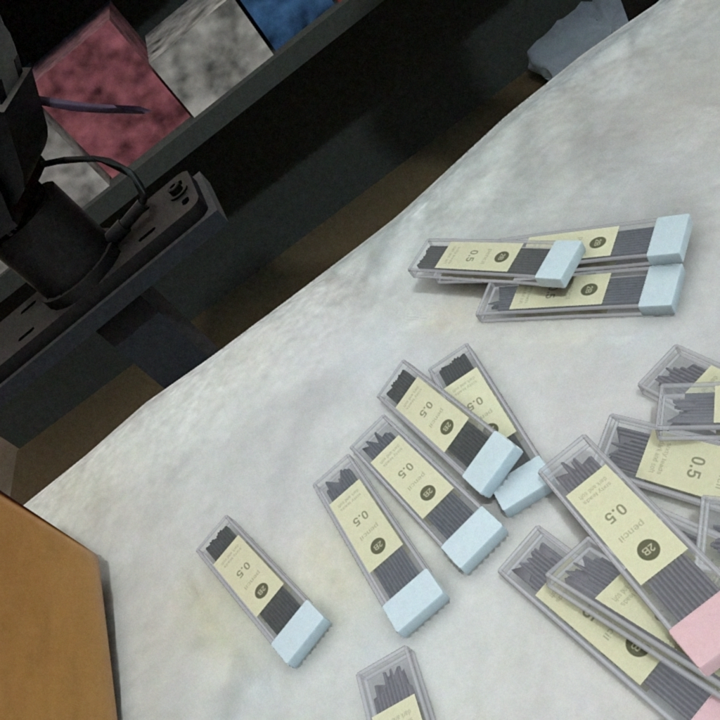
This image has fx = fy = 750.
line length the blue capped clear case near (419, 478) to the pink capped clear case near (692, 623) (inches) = 4.0
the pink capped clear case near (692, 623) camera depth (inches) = 6.6
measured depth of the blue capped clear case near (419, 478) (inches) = 9.9
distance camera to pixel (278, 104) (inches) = 51.1
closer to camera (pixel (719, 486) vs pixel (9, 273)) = pixel (719, 486)
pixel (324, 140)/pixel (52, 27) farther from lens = pixel (324, 140)
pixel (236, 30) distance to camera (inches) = 41.2
